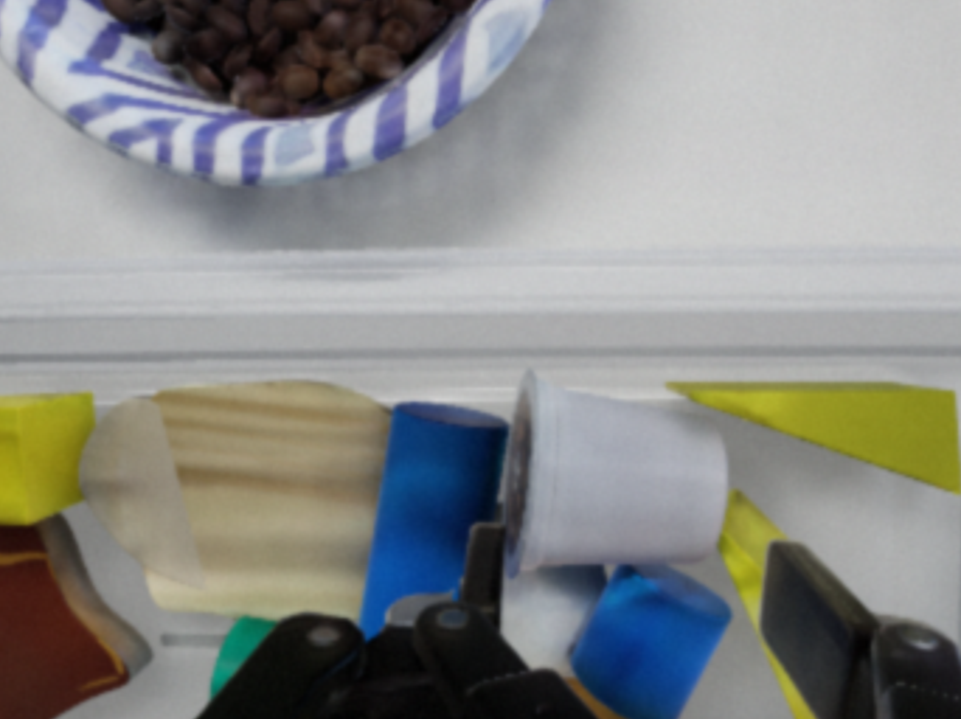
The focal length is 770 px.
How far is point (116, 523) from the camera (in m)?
0.20
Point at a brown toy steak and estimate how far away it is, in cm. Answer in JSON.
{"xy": [15, 652], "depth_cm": 21.0}
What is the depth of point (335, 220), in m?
0.21
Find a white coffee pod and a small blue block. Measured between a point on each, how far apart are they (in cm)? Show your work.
White coffee pod: pixel (602, 495), depth ~ 16.3 cm
Small blue block: pixel (664, 613), depth ~ 17.9 cm
Gap in the image plane ~ 3.5 cm
Depth gap = 17.9 - 16.3 = 1.6 cm
Distance = sqrt(gap in the image plane**2 + depth gap**2) = sqrt(3.5**2 + 1.6**2) = 3.8 cm
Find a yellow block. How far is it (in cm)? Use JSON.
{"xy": [883, 425], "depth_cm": 16.7}
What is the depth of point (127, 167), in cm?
21.2
